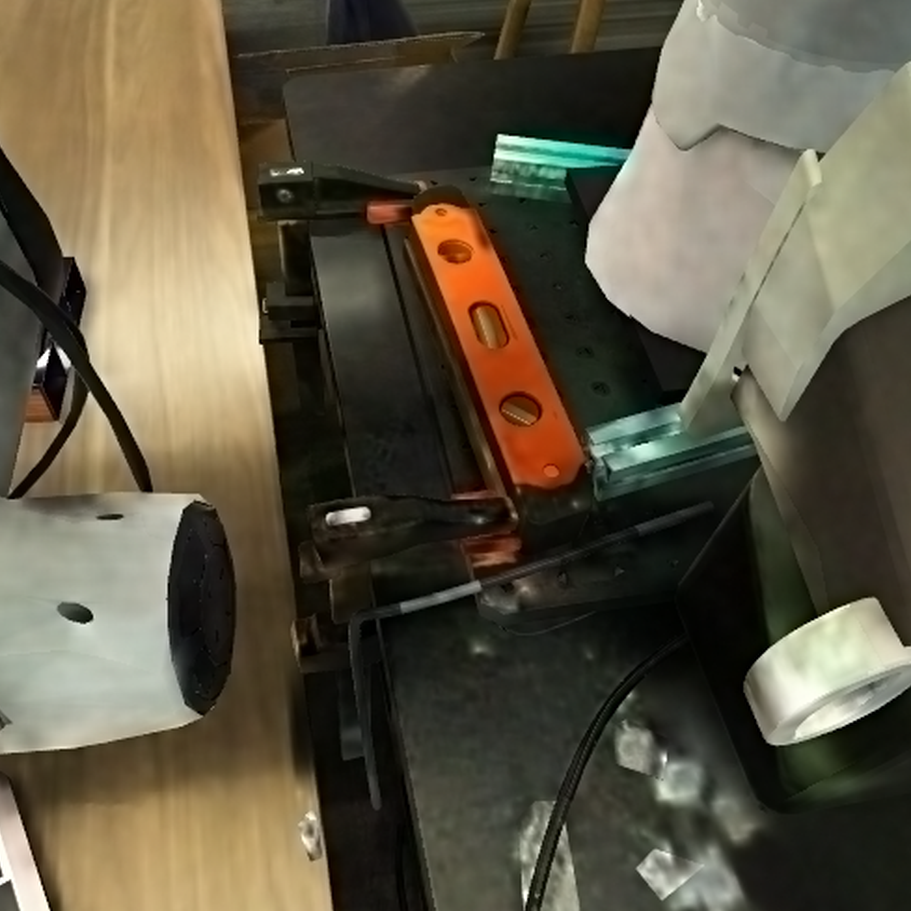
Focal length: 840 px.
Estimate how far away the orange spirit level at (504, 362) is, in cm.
41.6
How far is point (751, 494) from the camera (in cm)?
29.1
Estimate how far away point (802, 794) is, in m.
0.294
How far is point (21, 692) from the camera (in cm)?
23.2
